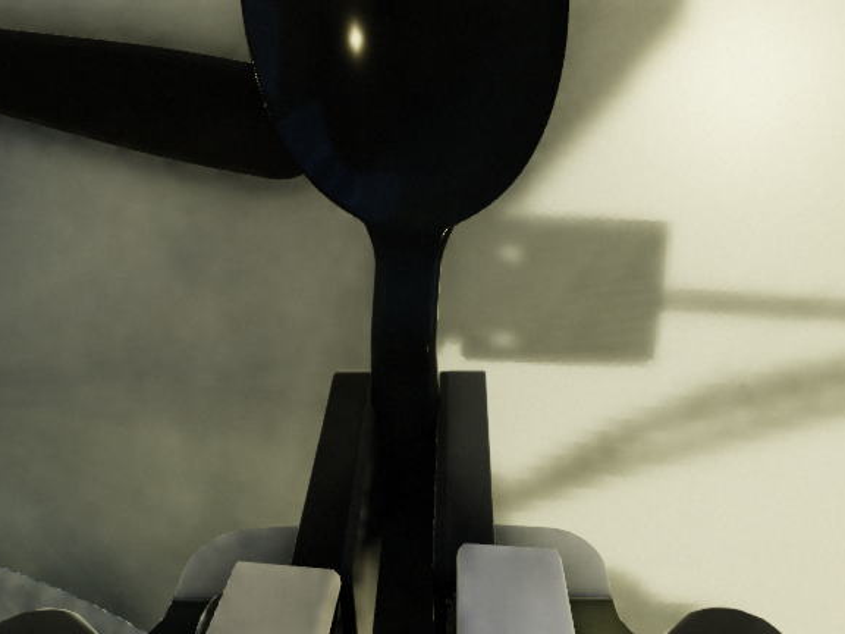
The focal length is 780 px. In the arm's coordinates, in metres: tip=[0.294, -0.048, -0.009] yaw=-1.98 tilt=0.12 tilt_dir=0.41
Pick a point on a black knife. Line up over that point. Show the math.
Black knife: at (9, 82)
Spot straight below the gripper: (438, 319)
Offset right in the picture ≈ -0.073 m
Offset up in the picture ≈ 0.045 m
Picture right, in the arm's axes = (cos(yaw), sin(yaw)) = (cos(-1.98), sin(-1.98)) = (-0.398, -0.917)
Picture up, in the arm's axes = (-sin(yaw), cos(yaw)) = (0.917, -0.398)
Move = offset right × picture right + offset up × picture up = -0.073 × (-0.398, -0.917) + 0.045 × (0.917, -0.398) = (0.070, 0.049) m
New position = tip + move = (0.294, -0.048) + (0.070, 0.049) = (0.364, 0.001) m
Distance to move = √(0.070² + 0.049²) = 0.085 m
Already lined up (within 0.02 m)? 0.085 ≥ 0.02, so no
